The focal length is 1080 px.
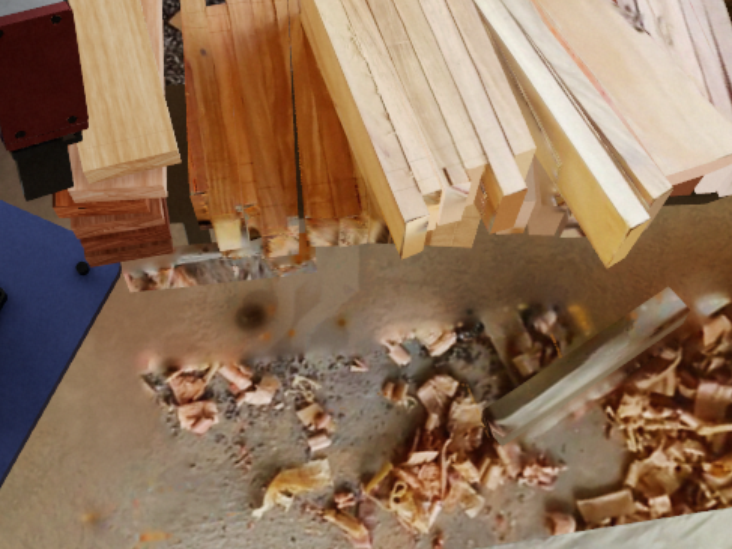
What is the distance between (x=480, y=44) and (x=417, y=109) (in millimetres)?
80

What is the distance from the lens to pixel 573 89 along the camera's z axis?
874 millimetres

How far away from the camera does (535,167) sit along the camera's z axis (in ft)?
3.100

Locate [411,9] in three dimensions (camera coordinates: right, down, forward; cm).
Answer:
(3.7, -21.8, 89.5)

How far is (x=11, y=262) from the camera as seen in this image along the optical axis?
1422mm

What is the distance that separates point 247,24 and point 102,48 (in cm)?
14.2

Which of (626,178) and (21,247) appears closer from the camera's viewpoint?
(626,178)

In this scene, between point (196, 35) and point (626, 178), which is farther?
point (196, 35)

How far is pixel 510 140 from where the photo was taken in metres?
0.856

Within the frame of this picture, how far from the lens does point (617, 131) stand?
86.1cm

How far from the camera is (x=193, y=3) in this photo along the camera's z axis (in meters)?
0.977

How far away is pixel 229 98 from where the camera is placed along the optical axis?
945mm

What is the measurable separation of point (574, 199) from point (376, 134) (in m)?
0.181

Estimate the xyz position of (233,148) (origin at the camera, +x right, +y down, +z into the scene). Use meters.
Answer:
(-0.113, -0.108, 0.929)

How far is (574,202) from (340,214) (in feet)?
0.651

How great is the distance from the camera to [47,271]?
1.419 m

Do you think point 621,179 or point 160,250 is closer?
point 621,179
